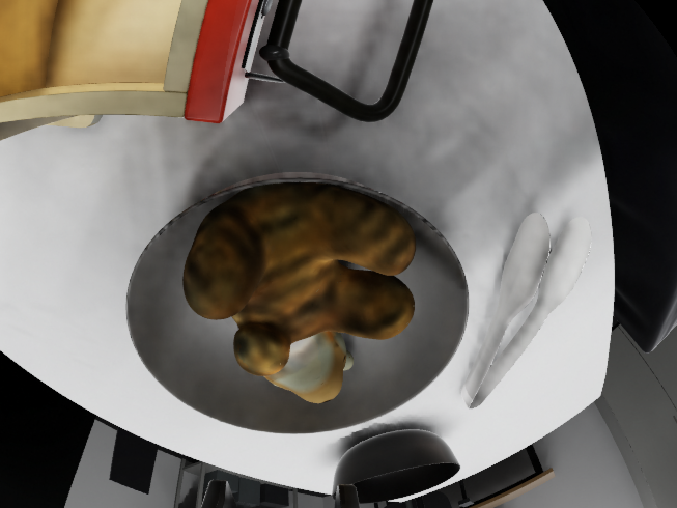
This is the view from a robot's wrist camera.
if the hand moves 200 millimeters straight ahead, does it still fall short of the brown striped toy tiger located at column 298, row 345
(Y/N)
N.
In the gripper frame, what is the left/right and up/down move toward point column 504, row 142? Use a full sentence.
The in-plane displacement from the gripper axis to point column 504, row 142 amounts to 12.8 centimeters right and 14.6 centimeters up.
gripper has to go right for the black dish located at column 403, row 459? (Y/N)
Y.
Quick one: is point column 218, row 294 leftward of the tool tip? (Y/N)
Y.
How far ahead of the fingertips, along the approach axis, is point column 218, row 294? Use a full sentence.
The fingertips would come level with point column 218, row 294 after a forward move of 1.6 centimeters.
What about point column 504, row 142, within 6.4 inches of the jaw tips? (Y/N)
N.
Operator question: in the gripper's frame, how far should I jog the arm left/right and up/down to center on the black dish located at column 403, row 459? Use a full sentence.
To line the gripper up with the black dish located at column 403, row 459 in its own frame, it should move 11.2 centimeters right and 15.4 centimeters down.
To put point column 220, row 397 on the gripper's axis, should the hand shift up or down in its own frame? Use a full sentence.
To aim directly at point column 220, row 397, the end effector must shift, in its own frame, down.
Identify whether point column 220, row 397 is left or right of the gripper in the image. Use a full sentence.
Relative to the end effector, point column 220, row 397 falls on the left.
